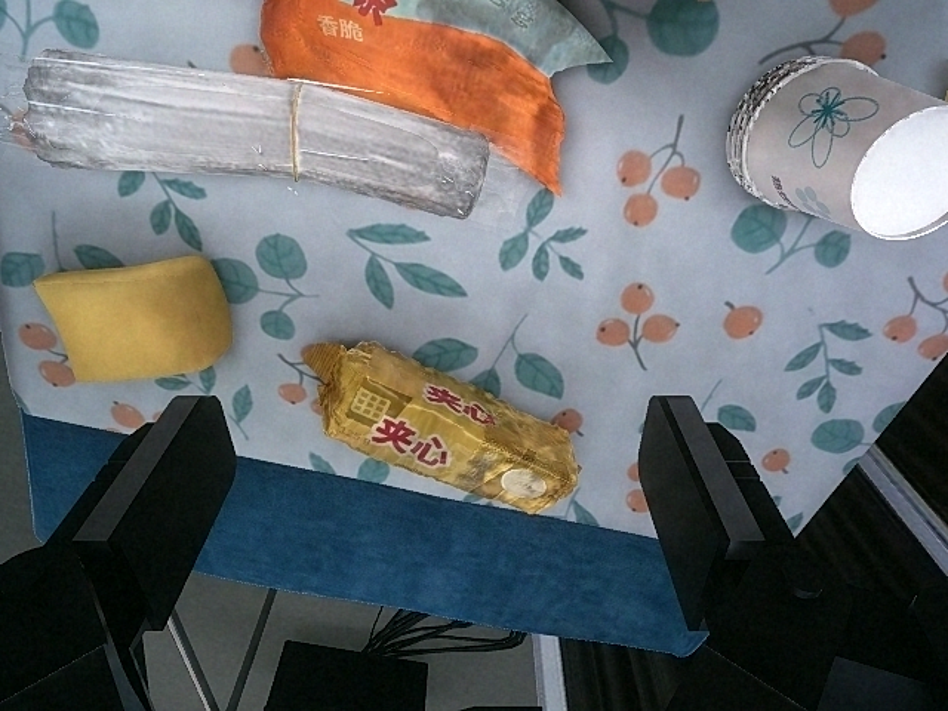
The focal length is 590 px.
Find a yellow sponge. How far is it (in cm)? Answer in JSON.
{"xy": [107, 313], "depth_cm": 33.6}
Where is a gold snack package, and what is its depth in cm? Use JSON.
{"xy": [390, 390], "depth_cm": 34.9}
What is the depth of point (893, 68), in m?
0.30
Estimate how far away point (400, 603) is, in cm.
52.0
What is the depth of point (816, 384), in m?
0.40
